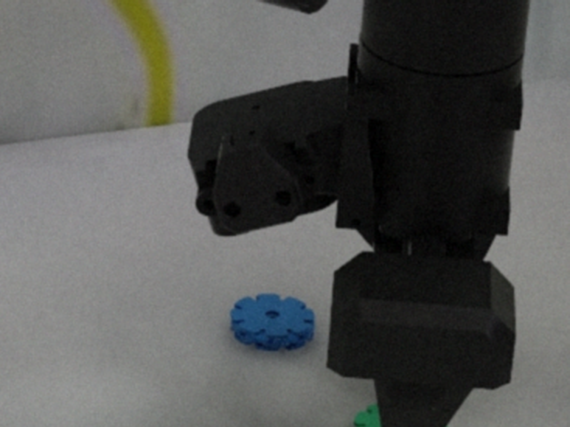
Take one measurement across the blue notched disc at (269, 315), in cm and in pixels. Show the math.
Physical size ≈ 3.4 cm
Opposite edges: (230, 315), (314, 315)
Size in the image = 314 - 230 = 84 px
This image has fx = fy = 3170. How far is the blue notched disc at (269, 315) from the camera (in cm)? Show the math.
Depth = focal length * physical size / size in the image = 3170 * 3.4 / 84 = 128.3 cm
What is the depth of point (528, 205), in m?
1.36
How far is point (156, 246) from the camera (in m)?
1.31
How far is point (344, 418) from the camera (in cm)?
119.7
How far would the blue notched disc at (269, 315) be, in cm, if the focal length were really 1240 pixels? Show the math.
Depth = focal length * physical size / size in the image = 1240 * 3.4 / 84 = 50.2 cm
